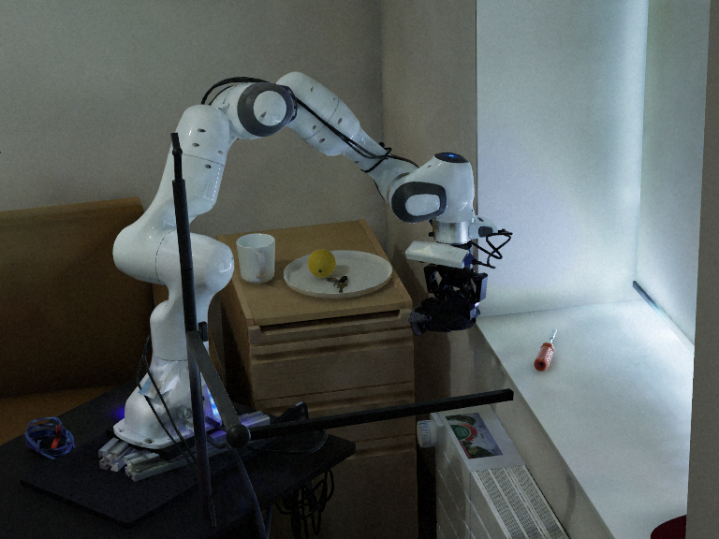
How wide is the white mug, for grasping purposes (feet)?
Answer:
Around 0.3 ft, I'd say.
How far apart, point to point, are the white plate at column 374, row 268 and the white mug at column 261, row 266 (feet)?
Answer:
They're about 1.0 ft apart.
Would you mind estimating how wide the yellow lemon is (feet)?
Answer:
I'd put it at 0.2 ft.
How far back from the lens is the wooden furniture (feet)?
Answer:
Looks like 13.9 ft.
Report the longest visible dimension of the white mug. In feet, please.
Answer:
Estimated 0.4 ft.
